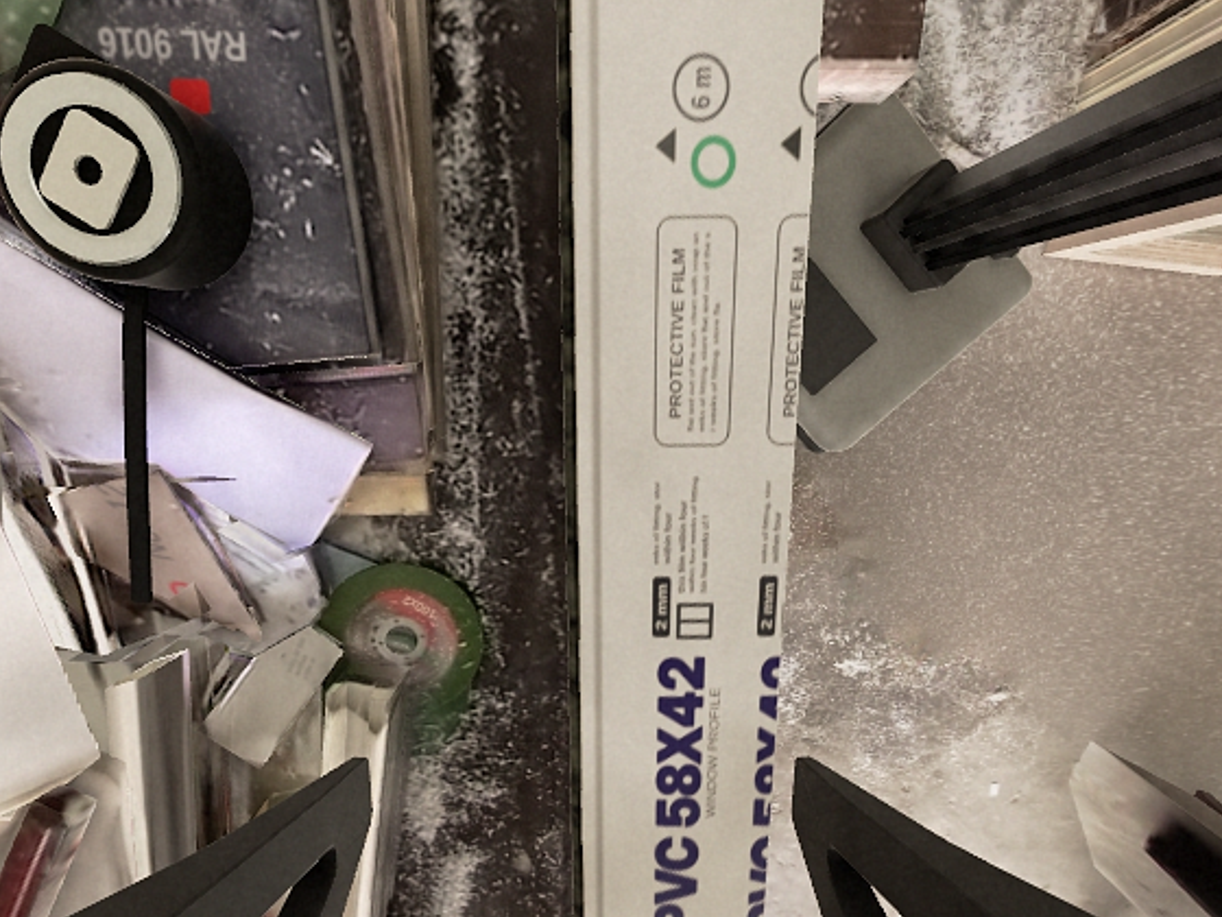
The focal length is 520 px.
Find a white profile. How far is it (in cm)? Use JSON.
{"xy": [695, 477], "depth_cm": 13.4}
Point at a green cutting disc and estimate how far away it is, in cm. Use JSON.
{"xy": [343, 623], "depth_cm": 27.3}
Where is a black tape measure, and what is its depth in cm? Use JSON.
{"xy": [180, 221], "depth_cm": 14.8}
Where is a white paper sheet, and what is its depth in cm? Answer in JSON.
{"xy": [3, 284], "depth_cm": 16.7}
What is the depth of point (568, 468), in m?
0.136
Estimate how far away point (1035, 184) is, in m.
0.585
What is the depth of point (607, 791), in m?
0.151
